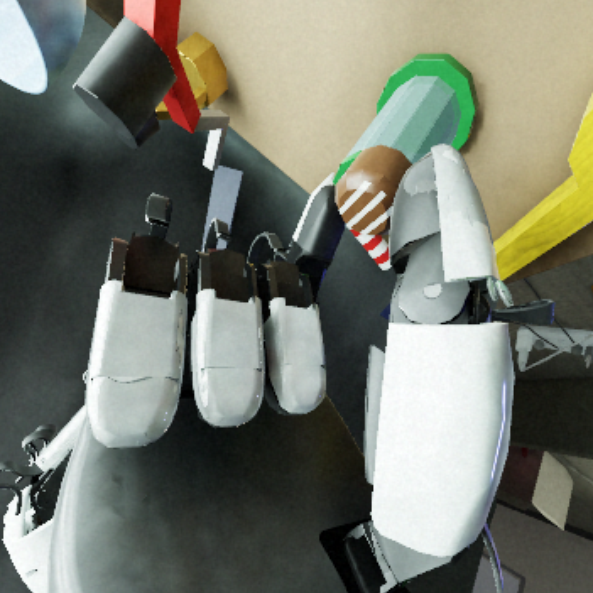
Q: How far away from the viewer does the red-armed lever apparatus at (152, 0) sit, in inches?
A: 3.8 in
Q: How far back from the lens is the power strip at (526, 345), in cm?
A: 112.3 cm
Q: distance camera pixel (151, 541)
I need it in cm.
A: 5.4 cm
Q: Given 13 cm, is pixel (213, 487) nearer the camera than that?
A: Yes
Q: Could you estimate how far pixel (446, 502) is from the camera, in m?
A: 0.047 m
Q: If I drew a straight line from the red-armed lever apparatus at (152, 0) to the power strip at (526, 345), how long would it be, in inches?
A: 58.3 in
